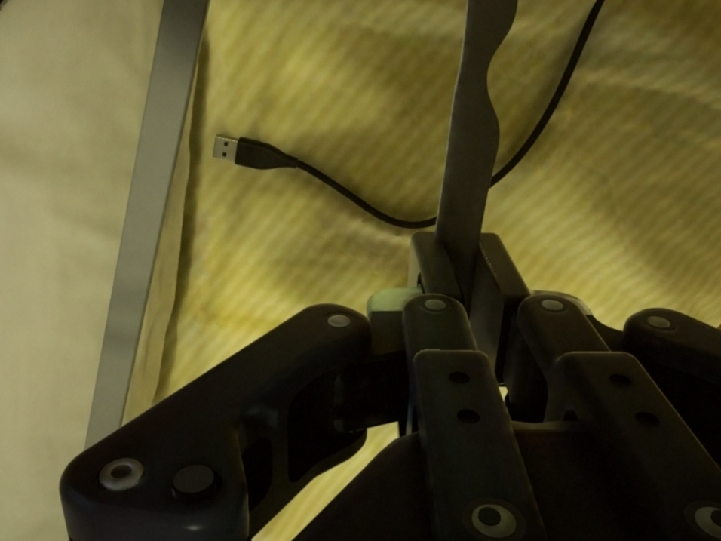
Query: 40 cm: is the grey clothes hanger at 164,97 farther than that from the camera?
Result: No.
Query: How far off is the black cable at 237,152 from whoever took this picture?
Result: 36.1 cm.
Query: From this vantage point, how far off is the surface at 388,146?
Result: 36.1 cm.
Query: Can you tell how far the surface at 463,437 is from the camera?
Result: 8.8 cm.
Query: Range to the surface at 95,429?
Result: 19.3 cm.
